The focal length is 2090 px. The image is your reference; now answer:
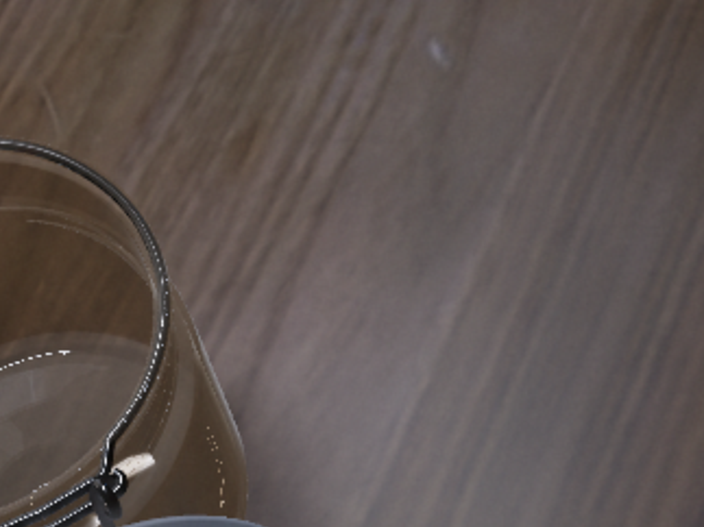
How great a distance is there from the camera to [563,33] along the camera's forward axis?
0.467 meters

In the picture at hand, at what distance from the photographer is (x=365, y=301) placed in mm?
437

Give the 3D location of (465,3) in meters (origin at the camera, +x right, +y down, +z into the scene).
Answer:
(0.026, -0.058, 0.475)

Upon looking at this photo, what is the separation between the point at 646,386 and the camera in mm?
418

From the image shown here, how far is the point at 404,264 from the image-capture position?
0.440m

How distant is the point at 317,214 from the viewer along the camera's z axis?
1.476 feet

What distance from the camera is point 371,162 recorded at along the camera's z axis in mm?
455

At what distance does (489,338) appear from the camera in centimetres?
42.8

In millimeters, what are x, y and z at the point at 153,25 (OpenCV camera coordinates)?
(-45, -54, 483)

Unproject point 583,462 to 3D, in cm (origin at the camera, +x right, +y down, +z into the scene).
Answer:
(4.6, 3.9, 41.0)

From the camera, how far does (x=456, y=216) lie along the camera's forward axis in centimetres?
44.5

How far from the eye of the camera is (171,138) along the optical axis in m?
0.466
